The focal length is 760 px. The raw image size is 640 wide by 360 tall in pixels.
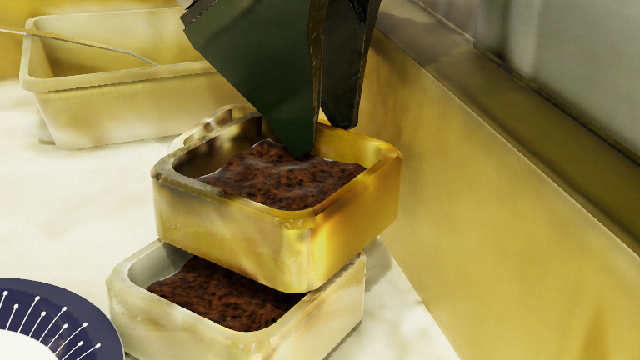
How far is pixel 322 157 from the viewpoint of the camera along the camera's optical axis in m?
0.380

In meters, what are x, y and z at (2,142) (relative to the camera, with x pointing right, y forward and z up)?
(-0.223, 0.538, 0.026)

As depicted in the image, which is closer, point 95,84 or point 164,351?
point 164,351

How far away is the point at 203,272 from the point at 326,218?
7.7cm

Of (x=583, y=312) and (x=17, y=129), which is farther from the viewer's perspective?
(x=17, y=129)

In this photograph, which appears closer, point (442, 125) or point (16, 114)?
point (442, 125)

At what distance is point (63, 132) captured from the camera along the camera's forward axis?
0.519 m

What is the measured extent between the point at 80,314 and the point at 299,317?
105mm

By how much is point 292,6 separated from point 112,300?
0.488 ft

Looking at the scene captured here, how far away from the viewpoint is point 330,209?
31.5 centimetres

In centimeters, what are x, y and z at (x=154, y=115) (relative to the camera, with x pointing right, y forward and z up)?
(-11.6, 53.7, 4.5)

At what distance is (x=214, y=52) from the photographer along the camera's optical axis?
13.96 inches

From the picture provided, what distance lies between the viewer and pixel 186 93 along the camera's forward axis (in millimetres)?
536

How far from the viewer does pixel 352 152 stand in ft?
1.240

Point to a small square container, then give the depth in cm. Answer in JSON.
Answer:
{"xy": [272, 192], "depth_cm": 34.7}

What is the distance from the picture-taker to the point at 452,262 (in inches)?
13.57

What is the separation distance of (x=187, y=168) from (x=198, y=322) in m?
0.083

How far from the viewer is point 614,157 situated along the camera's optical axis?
0.273 m
